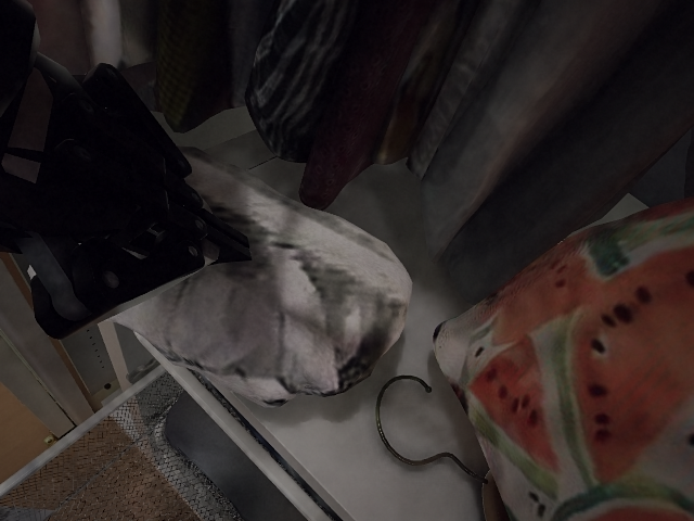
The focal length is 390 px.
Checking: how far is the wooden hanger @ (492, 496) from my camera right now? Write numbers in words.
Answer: twenty-three centimetres
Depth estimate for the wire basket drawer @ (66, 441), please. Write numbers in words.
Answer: forty centimetres
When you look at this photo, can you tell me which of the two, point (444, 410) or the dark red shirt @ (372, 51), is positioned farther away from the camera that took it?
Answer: point (444, 410)
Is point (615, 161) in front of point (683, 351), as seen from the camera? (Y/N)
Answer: N
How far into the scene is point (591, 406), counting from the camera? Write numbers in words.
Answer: fifteen centimetres
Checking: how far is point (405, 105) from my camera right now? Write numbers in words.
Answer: twenty-three centimetres
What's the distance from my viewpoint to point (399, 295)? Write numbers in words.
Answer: twenty-three centimetres
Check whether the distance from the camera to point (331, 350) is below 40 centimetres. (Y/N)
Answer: Y
